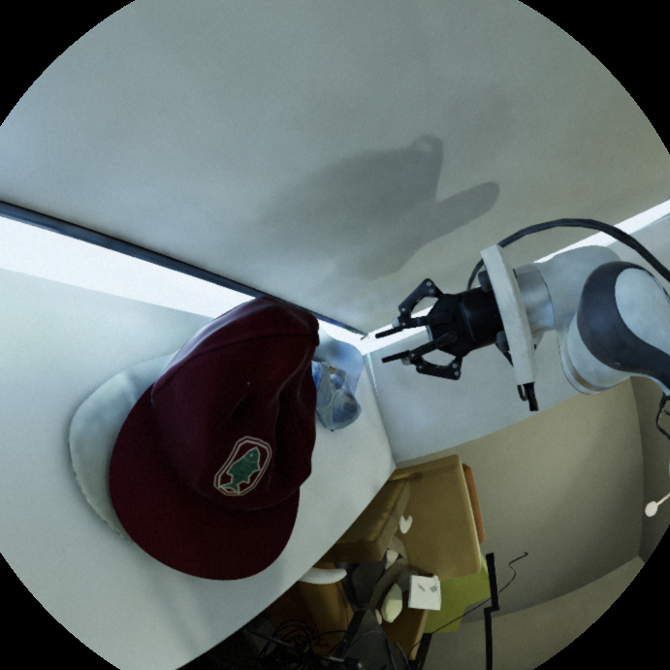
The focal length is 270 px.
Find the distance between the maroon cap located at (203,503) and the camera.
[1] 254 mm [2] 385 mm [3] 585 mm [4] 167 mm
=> [4] 167 mm
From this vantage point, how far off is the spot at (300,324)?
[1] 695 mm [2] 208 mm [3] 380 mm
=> [2] 208 mm
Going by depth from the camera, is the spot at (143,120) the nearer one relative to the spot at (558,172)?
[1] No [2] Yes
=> [2] Yes
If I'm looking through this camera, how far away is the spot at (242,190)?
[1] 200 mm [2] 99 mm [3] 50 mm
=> [1] 200 mm
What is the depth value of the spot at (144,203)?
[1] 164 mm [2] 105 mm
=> [1] 164 mm
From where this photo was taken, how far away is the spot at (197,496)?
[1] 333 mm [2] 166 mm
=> [2] 166 mm
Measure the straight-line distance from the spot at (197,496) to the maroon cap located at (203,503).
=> 8 mm
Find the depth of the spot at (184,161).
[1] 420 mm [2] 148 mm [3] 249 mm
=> [2] 148 mm
